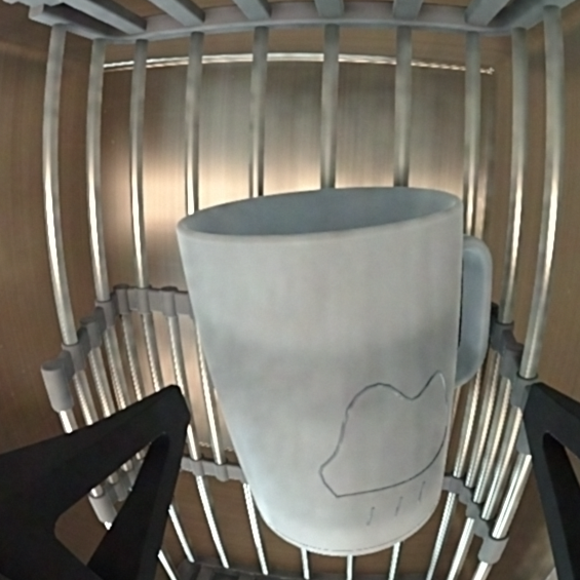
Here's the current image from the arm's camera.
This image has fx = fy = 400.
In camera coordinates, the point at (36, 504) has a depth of 55 millimetres.
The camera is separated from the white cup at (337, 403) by 90 millimetres.
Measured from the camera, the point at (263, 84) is 145 millimetres away.
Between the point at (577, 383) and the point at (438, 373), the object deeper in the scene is the point at (577, 383).
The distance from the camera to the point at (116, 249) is 353 millimetres.
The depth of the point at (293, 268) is 78 millimetres.
